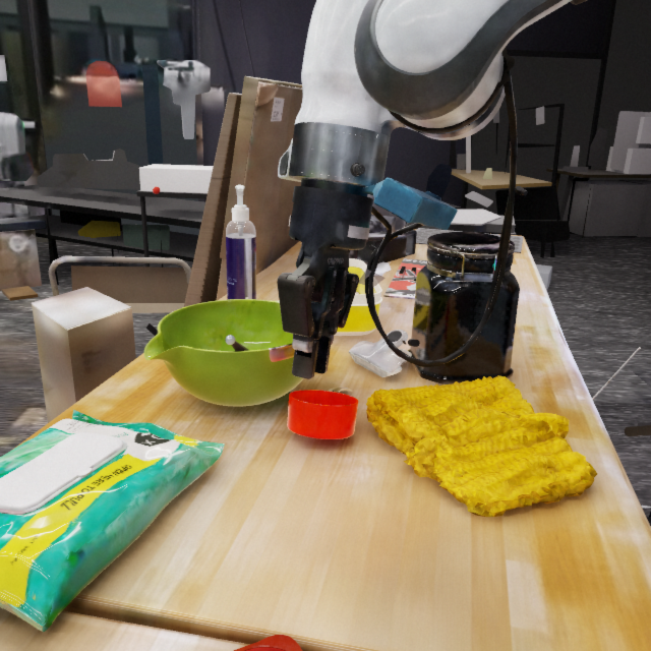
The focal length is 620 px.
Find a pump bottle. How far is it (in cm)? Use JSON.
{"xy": [241, 223], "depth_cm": 97.4}
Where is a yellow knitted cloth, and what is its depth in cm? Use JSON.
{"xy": [476, 452], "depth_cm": 59.9}
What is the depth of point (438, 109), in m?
0.436
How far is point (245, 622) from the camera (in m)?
0.419
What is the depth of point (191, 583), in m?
0.452
